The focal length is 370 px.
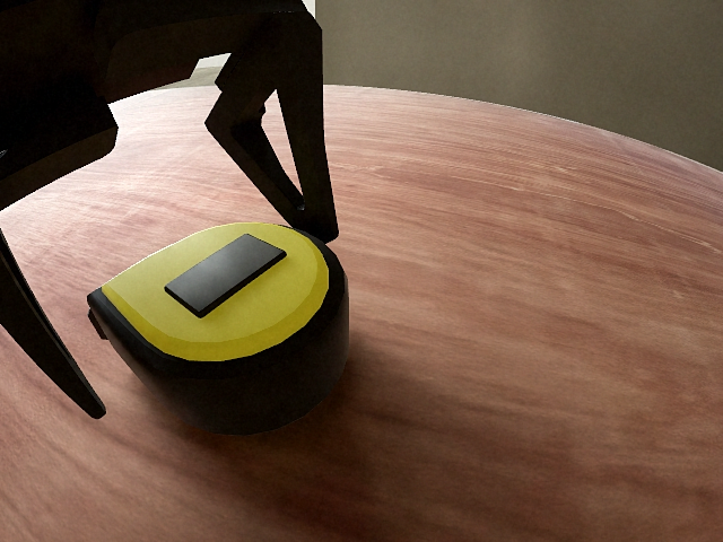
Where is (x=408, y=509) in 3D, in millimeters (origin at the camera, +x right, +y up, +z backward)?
(12, -61, -82)

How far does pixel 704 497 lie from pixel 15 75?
0.248 meters

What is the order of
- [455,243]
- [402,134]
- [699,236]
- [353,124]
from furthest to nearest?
[353,124] → [402,134] → [699,236] → [455,243]

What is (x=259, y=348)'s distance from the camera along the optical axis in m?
0.081

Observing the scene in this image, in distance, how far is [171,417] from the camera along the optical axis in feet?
0.326

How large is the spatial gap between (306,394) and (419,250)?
9.8 centimetres

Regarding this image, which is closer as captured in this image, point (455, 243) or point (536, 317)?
point (536, 317)

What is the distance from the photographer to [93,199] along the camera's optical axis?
0.705 feet

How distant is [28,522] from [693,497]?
0.205 m

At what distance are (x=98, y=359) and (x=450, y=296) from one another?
13.9cm

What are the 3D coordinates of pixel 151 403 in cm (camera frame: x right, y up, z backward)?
(-6.7, -4.3, -10.2)

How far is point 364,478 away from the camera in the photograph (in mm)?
89

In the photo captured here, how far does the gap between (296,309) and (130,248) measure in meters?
0.133

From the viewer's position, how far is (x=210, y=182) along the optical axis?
22.7cm

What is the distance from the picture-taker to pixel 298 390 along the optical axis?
0.088 m

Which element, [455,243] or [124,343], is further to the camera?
[455,243]

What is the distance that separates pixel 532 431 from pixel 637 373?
0.185 ft

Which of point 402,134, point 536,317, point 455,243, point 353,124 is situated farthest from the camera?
point 353,124

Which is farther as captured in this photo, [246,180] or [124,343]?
[246,180]

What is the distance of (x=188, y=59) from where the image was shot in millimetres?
94

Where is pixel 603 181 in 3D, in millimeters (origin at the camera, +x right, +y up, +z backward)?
(199, 74, -257)

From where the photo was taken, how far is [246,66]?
113mm

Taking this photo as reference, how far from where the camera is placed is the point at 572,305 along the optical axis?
0.467 ft
